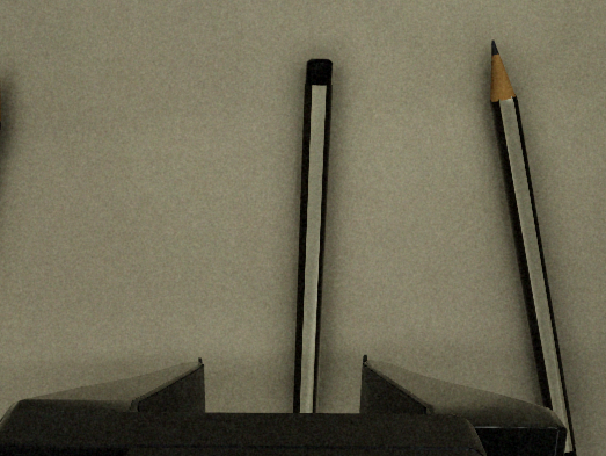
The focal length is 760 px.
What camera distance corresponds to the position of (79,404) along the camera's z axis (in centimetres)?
11.2

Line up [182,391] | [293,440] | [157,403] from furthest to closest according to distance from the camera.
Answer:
[182,391], [157,403], [293,440]

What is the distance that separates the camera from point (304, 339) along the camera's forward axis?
23.2 centimetres

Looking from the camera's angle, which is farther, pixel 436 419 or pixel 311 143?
pixel 311 143

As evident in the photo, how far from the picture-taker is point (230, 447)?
0.10m

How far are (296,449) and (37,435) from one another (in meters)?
0.03

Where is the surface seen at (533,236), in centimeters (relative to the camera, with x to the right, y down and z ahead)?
(6.7, 0.2, 22.5)

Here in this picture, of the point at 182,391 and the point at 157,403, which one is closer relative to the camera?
the point at 157,403

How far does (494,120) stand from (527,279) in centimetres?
4.9

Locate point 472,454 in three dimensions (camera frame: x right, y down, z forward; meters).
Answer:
(0.021, 0.029, 0.097)

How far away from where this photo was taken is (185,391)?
15.4cm

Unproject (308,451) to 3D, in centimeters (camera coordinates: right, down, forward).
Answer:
(0.1, 2.8, 9.7)

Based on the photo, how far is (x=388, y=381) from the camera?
14.5 centimetres

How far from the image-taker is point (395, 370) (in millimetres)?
158

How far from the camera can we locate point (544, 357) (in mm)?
235

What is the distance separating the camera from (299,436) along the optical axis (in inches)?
3.97

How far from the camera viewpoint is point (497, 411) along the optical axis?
11.2 cm

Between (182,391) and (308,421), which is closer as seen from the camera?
(308,421)

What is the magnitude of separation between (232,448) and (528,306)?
156 millimetres

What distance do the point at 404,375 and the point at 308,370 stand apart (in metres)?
0.09

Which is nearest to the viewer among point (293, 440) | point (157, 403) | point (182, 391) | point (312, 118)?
point (293, 440)

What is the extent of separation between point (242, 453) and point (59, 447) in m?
0.02

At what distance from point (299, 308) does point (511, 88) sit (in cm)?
8.8
